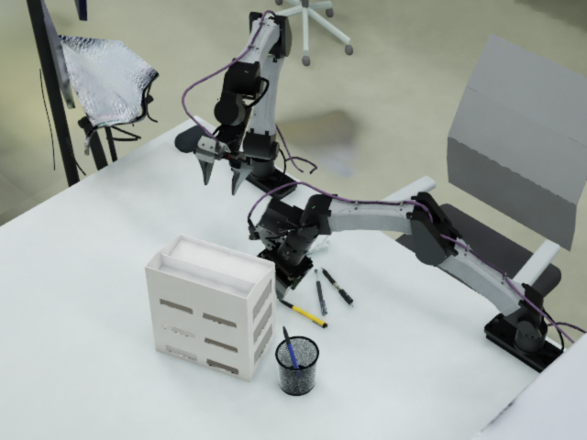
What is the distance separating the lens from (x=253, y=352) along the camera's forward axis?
2063 millimetres

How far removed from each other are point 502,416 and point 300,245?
0.589 m

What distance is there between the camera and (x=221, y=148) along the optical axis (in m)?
2.125

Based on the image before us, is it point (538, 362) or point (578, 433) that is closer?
point (578, 433)

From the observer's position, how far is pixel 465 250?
2013mm

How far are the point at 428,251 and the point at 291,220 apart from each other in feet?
0.984

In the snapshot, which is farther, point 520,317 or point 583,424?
point 520,317

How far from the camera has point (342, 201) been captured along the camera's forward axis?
2.036 meters

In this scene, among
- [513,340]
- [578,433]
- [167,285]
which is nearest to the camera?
[578,433]

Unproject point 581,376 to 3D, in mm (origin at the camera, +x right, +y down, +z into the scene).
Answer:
(533, 290, 1802)

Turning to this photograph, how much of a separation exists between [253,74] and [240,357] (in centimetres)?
62.9

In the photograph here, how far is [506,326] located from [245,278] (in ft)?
1.995

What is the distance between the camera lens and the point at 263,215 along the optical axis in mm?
2080

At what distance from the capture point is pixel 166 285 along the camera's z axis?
78.61 inches

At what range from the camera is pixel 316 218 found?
202.7 cm

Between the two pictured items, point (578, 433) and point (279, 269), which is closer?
point (578, 433)

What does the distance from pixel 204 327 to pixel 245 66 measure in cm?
60.2

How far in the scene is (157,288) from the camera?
2.015 m

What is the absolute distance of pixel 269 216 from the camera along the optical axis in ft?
6.828

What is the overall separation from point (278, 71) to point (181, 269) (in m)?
0.640

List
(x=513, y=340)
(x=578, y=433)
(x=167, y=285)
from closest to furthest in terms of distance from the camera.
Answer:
1. (x=578, y=433)
2. (x=167, y=285)
3. (x=513, y=340)

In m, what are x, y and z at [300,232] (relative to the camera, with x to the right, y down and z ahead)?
(0.014, 0.026, 2.056)

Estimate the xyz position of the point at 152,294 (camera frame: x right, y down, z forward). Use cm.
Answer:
(-29.4, 15.6, 203.5)
